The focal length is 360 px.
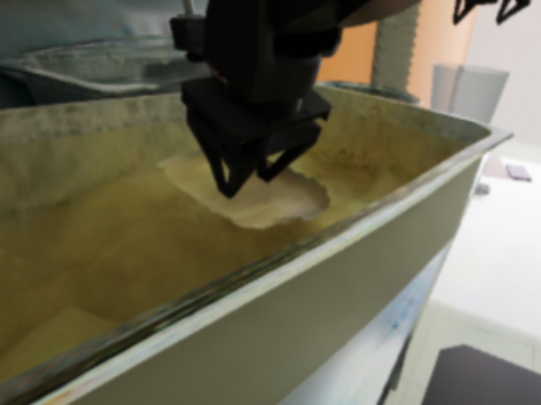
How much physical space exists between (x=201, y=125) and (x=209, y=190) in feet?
0.26

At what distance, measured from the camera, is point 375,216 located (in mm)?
187

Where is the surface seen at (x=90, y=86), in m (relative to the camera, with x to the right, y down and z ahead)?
(-0.198, -0.133, 0.494)

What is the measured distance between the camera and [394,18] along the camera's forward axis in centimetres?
184.3

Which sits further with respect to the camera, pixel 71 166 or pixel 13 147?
pixel 71 166

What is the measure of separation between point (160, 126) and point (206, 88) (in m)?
0.16

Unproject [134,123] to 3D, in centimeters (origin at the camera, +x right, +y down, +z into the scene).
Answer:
(-12.7, -7.8, 41.5)

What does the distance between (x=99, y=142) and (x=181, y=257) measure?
14.1cm

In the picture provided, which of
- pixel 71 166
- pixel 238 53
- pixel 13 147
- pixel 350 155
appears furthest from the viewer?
pixel 350 155

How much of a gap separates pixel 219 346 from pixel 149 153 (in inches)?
12.13

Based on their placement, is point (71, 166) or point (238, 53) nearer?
point (238, 53)

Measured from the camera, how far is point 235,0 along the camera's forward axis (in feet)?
0.73

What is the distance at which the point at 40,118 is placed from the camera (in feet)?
1.20

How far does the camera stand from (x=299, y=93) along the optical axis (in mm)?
255

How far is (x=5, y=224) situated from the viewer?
1.166 ft

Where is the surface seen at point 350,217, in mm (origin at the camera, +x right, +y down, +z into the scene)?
(46, 9, 184)

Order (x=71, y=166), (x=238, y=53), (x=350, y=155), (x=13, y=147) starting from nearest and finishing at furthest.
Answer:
(x=238, y=53), (x=13, y=147), (x=71, y=166), (x=350, y=155)

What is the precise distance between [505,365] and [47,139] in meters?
1.14

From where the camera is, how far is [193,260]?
35.0 cm

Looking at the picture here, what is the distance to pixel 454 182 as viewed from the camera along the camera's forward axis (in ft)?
1.00

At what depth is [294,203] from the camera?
334mm

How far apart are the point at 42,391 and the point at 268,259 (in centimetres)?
7.9
